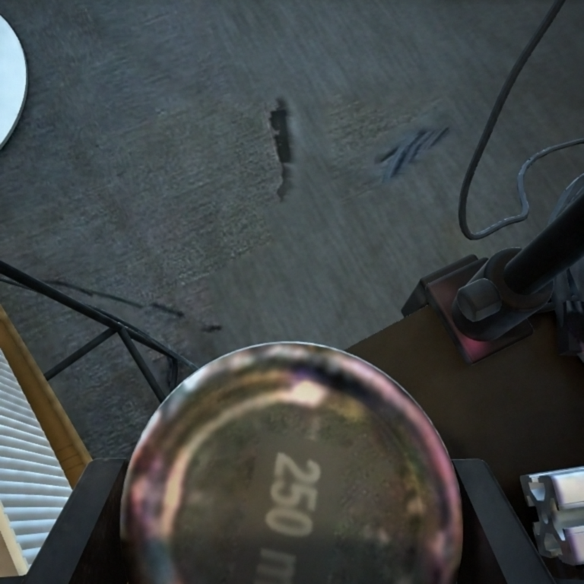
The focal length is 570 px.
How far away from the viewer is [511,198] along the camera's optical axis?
118.8 centimetres

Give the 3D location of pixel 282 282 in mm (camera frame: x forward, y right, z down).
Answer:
(1133, -19, -19)

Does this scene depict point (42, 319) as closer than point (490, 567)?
No

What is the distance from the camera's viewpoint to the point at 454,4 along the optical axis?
53.11 inches

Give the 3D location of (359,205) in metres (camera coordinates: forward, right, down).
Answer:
(1.185, 0.140, -0.179)

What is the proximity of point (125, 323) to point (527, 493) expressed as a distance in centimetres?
54.9

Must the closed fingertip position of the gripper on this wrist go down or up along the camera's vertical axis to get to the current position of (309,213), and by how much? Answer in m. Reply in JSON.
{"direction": "up", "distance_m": 0.201}

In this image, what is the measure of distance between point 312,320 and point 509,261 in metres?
0.837

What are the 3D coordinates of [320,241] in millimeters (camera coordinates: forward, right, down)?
(1161, 58, -103)

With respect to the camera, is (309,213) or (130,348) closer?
(130,348)

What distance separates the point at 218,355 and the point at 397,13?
0.903 metres

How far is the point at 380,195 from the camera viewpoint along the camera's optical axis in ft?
3.912

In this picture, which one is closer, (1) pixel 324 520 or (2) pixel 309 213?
(1) pixel 324 520

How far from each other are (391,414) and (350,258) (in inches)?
41.83

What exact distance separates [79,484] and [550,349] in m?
0.306

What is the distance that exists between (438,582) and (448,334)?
10.40 inches

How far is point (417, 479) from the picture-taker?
92 millimetres

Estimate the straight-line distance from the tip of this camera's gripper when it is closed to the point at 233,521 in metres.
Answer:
0.024

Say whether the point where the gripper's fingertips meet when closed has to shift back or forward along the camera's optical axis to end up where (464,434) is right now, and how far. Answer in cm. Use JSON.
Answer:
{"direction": "forward", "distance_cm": 20.9}

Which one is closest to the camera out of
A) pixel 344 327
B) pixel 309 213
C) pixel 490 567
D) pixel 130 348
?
pixel 490 567

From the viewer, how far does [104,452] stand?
1.033 meters

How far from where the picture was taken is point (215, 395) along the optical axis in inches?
3.78

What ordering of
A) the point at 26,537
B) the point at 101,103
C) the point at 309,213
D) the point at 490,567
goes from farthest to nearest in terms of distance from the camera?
1. the point at 101,103
2. the point at 309,213
3. the point at 26,537
4. the point at 490,567

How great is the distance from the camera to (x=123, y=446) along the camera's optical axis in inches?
40.80

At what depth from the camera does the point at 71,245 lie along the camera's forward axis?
1.161 meters

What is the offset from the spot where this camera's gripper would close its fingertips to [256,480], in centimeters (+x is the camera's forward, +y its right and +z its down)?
(-2.0, -0.6, -0.7)

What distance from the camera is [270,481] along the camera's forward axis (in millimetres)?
92
